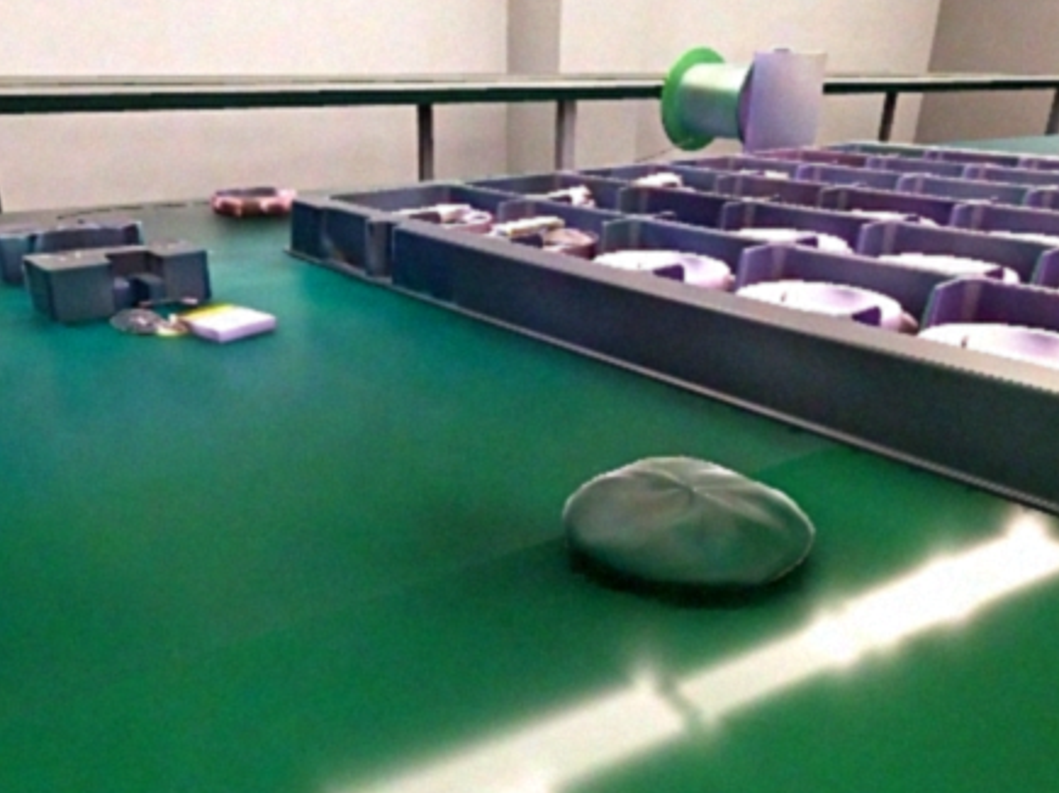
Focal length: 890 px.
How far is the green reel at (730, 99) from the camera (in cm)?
58.6
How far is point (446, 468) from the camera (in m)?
0.180
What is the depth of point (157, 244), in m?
0.299
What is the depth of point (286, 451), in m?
0.187
